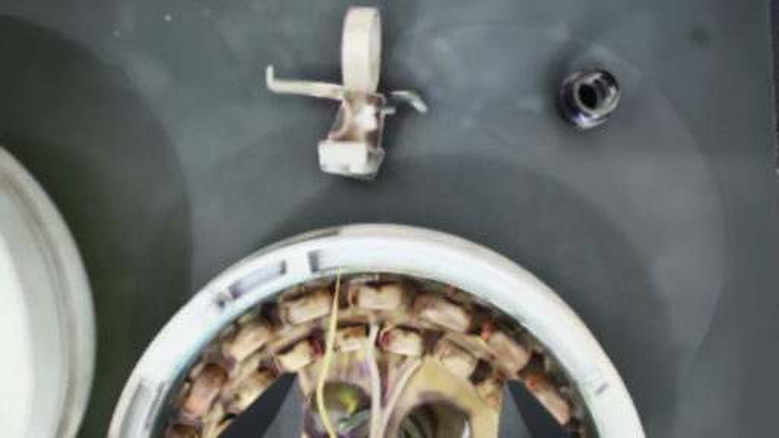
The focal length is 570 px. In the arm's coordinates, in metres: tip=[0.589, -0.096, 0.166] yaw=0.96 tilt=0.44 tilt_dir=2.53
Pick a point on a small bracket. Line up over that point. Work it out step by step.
Small bracket: pixel (340, 155)
Where the gripper would land: (403, 301)
Offset right in the image ≈ -0.026 m
Offset up in the image ≈ 0.055 m
Image right, in the arm's axes = (cos(yaw), sin(yaw)) = (cos(0.96), sin(0.96)) = (0.574, 0.819)
Image up, in the arm's axes = (-sin(yaw), cos(yaw)) = (-0.819, 0.574)
Move = offset right × image right + offset up × image up = -0.026 × (0.574, 0.819) + 0.055 × (-0.819, 0.574) = (-0.060, 0.010) m
Goal = tip + move = (0.589, -0.096) + (-0.060, 0.010) = (0.529, -0.086) m
Distance to move = √((-0.060)² + 0.010²) = 0.061 m
Already lined up (within 0.02 m)? 0.061 ≥ 0.02, so no
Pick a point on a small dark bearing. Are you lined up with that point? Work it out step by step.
Small dark bearing: pixel (606, 81)
Where the gripper would land: (403, 301)
Offset right in the image ≈ 0.081 m
Offset up in the image ≈ 0.088 m
Image right, in the arm's axes = (cos(yaw), sin(yaw)) = (cos(0.96), sin(0.96)) = (0.574, 0.819)
Image up, in the arm's axes = (-sin(yaw), cos(yaw)) = (-0.819, 0.574)
Move = offset right × image right + offset up × image up = 0.081 × (0.574, 0.819) + 0.088 × (-0.819, 0.574) = (-0.026, 0.117) m
Goal = tip + move = (0.589, -0.096) + (-0.026, 0.117) = (0.563, 0.021) m
Distance to move = √((-0.026)² + 0.117²) = 0.120 m
Lined up (within 0.02 m)? 0.120 ≥ 0.02, so no
